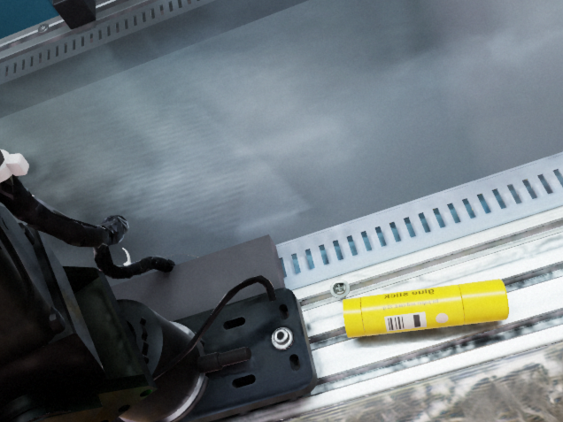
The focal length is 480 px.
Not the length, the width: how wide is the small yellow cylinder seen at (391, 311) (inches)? About 1.0 in.
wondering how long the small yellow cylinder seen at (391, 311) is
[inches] About 3.9 in.
